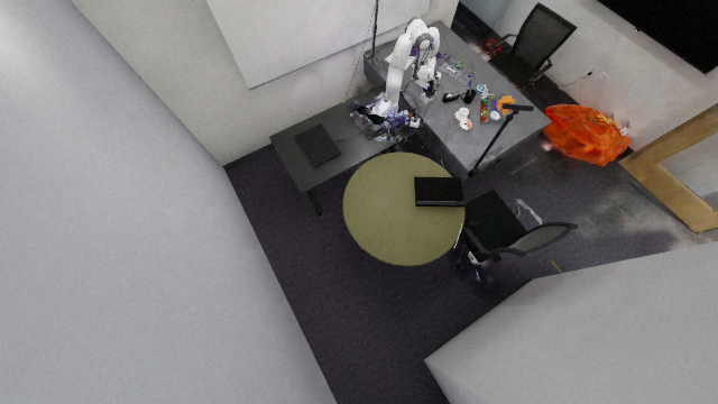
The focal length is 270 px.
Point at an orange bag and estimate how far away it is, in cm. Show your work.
Location: (596, 137)
Edges: (575, 158), (593, 109)
Size in the image = √((593 − 575)² + (158 − 109)²) = 52 px
Physical size ≈ 51.8 cm
Depth = focal length × physical size ÷ size in the image = 270 × 51.8 ÷ 52 = 269.0 cm
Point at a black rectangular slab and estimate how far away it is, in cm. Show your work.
Location: (439, 198)
Edges: (415, 192), (461, 192)
Size in the image = 461 − 415 = 46 px
Physical size ≈ 35.4 cm
Depth = focal length × physical size ÷ size in the image = 270 × 35.4 ÷ 46 = 207.8 cm
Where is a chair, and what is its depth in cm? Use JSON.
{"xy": [493, 223], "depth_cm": 224.4}
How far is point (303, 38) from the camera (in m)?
2.184
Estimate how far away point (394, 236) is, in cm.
195.6
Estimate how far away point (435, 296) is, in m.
2.460
